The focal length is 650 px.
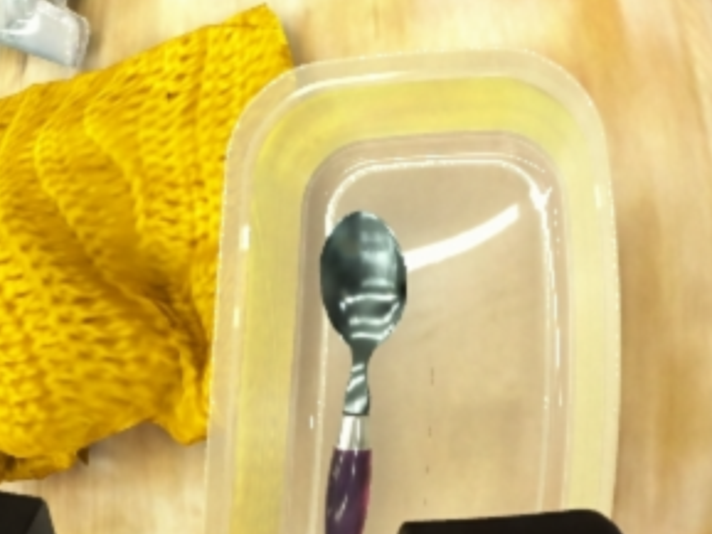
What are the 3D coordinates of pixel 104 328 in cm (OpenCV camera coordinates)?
(-8.5, 2.2, 21.0)

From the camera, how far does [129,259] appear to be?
9.29 inches

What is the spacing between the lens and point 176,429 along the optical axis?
23.1 centimetres

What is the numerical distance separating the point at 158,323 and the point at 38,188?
0.07 m

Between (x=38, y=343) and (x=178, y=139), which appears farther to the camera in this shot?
(x=178, y=139)

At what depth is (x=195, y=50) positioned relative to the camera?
26.0 centimetres

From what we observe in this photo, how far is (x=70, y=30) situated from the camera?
0.903 feet

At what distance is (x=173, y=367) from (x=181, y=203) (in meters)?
0.06

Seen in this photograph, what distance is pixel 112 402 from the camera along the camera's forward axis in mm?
211

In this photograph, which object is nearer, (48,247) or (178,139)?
(48,247)

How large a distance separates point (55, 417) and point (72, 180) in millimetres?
91

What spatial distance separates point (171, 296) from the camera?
0.798 feet

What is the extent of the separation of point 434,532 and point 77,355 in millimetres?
185

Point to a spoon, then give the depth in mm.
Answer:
(351, 264), 237 mm

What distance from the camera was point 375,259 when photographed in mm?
234

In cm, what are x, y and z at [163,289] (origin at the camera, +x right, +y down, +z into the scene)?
(-7.4, 0.9, 24.3)

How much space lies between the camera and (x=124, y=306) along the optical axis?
0.22 m
